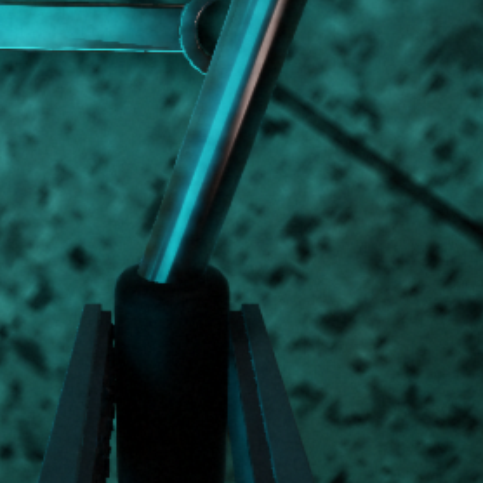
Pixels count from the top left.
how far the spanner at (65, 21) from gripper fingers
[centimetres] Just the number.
9.8

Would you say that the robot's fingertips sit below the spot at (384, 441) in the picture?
no

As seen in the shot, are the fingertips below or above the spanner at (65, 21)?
below

